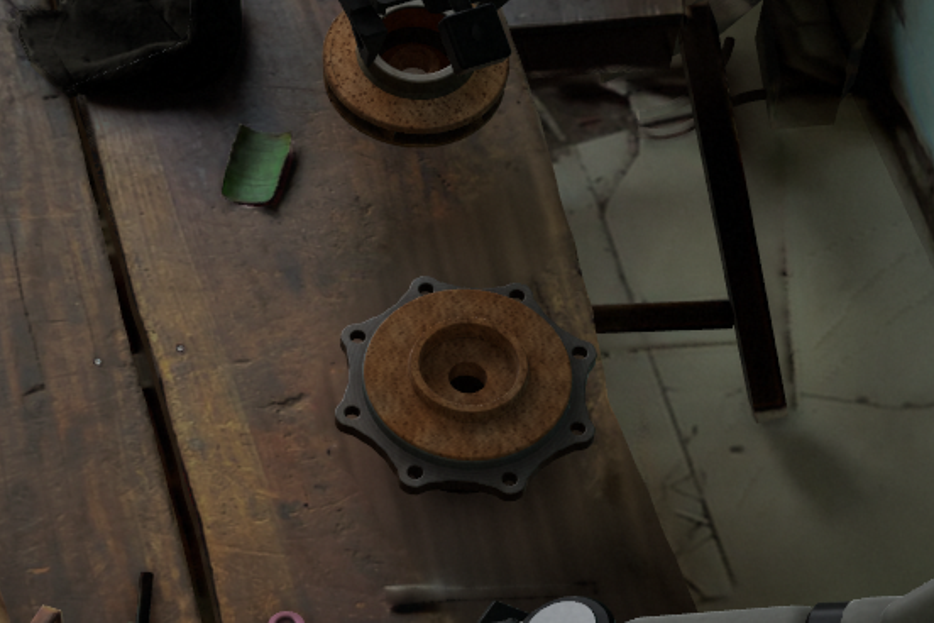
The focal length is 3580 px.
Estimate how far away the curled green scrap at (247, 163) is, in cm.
281.3
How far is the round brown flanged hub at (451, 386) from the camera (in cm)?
255.7
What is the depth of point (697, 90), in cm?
337.9
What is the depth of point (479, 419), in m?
2.54
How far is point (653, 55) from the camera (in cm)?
335.5
